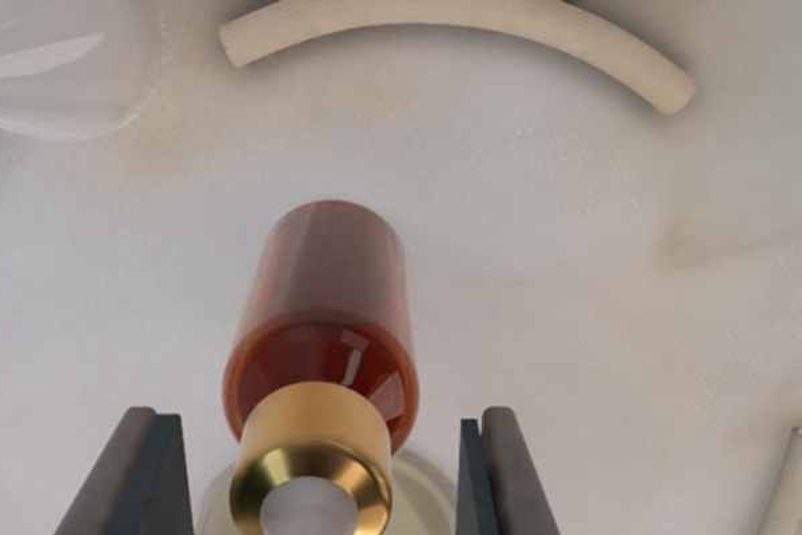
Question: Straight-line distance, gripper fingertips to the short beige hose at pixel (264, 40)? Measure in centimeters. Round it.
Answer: 8

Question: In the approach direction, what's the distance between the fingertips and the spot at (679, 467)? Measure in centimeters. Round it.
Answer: 7

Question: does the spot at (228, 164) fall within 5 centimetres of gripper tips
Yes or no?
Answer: no

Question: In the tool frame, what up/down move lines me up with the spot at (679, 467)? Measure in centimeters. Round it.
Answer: 5 down

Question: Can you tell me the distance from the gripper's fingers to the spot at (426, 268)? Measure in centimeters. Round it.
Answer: 8

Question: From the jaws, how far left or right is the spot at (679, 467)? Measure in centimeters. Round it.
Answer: 8 to the right

